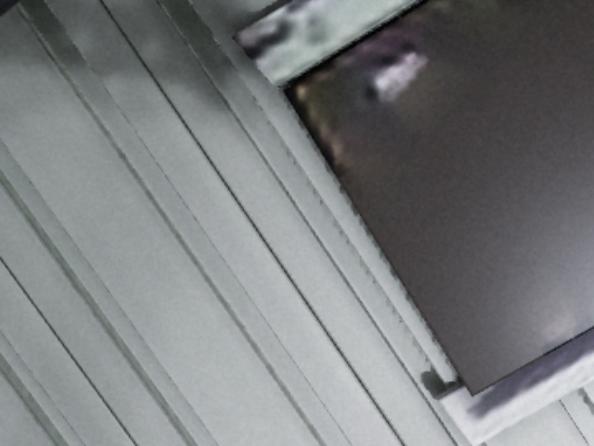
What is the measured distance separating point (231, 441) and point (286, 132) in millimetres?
125

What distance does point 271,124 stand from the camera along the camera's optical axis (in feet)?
1.21

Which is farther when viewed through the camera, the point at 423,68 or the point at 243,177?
the point at 243,177

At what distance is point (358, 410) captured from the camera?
1.245 ft

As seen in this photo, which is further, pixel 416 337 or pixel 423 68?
pixel 416 337

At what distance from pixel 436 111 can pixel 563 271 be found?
0.08 m

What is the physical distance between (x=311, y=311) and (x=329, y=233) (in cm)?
3.2

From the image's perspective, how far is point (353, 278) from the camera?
0.39m

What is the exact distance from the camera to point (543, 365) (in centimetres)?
36.4

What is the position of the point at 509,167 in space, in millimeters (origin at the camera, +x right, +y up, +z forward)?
(79, 21, 351)

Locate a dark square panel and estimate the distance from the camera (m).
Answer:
[583,159], 0.349 m

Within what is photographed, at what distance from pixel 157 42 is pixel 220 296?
0.329ft

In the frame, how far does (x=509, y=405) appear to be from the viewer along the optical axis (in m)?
0.37

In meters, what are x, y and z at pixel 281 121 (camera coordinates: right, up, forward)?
(-0.006, 0.039, 0.369)

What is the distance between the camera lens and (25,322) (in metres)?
0.39

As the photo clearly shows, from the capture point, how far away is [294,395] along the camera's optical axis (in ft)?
1.29

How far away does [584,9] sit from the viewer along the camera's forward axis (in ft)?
1.12

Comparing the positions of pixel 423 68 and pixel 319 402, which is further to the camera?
pixel 319 402
